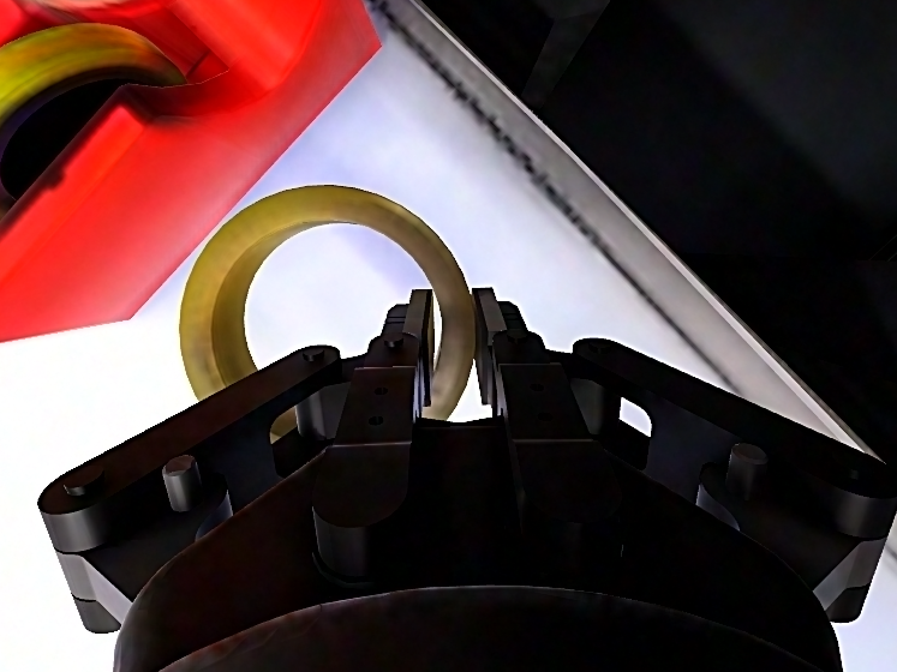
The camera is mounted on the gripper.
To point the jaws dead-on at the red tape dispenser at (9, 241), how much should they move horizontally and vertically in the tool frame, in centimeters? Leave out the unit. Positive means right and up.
(-14.7, 2.4)
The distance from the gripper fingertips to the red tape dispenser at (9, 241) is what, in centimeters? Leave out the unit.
14.9
